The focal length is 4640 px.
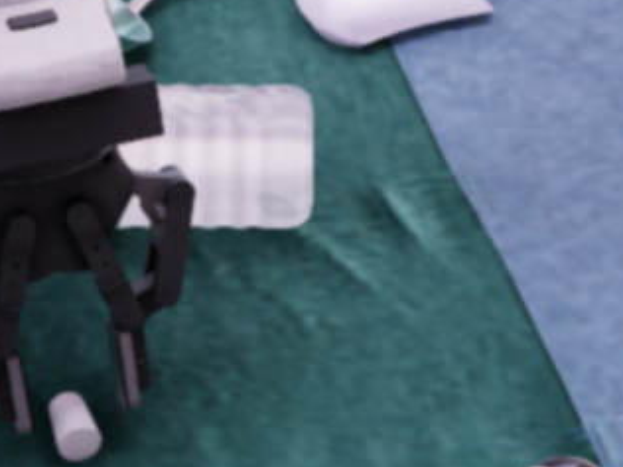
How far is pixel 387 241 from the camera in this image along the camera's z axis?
218.6 cm

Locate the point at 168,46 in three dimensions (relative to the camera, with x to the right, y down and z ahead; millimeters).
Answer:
(-70, -92, 2278)

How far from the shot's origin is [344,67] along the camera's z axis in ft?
7.439

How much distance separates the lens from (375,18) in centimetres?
227.1

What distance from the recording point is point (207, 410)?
2114mm

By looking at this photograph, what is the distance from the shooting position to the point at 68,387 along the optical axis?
2124 mm

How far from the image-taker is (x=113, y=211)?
2051mm

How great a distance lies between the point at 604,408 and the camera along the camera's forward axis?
2.114m

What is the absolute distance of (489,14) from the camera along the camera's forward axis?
7.525 ft

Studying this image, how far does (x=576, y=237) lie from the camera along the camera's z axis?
7.179 feet
